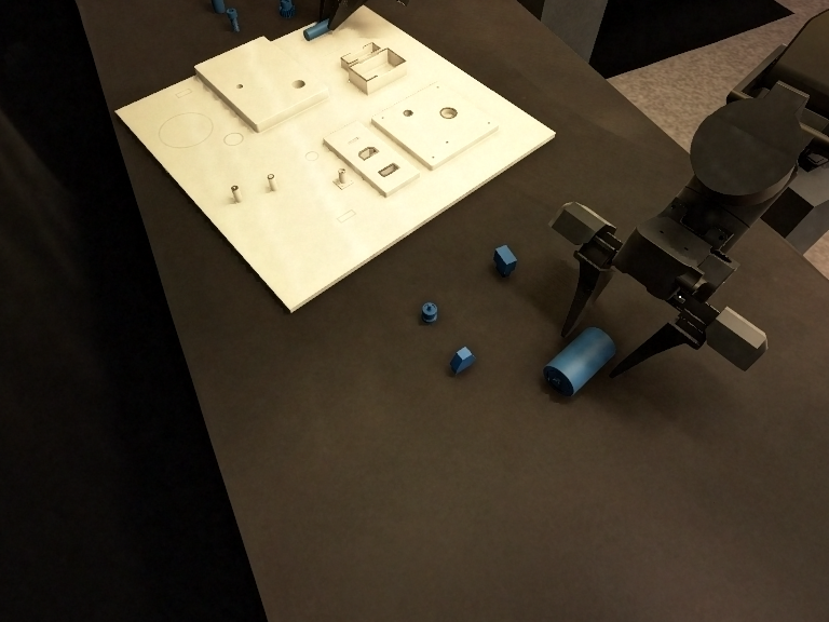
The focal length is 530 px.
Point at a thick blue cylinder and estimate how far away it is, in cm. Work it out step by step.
Position in the image: (587, 361)
Edges: (551, 387), (607, 334)
Size in pixels = sqrt((607 - 551)^2 + (387 - 334)^2) = 77 px
True size ≈ 6.6 cm
Distance = focal length * true size / size in pixels = 530 * 6.6 / 77 = 45.4 cm
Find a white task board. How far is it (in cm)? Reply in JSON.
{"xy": [321, 183], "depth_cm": 58.7}
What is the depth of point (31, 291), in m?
1.110
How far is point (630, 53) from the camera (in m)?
2.181
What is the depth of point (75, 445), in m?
1.009
